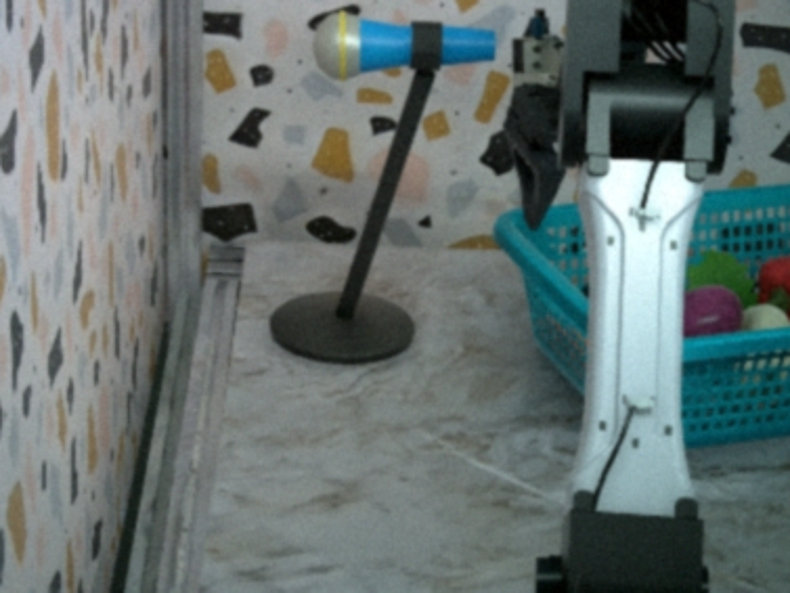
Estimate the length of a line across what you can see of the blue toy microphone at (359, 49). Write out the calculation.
Real size ≈ 7.1 cm
Edges: (313, 39), (410, 60)
Size in pixels = √((410 − 313)² + (60 − 39)²) = 99 px
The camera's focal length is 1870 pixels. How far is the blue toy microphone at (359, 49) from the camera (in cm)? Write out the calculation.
Depth = focal length × real size / size in pixels = 1870 × 7.1 / 99 = 134.1 cm
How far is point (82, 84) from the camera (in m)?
1.233
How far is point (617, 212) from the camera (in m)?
1.006
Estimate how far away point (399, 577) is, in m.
1.206
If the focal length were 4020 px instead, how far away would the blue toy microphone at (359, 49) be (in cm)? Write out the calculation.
Depth = focal length × real size / size in pixels = 4020 × 7.1 / 99 = 288.3 cm
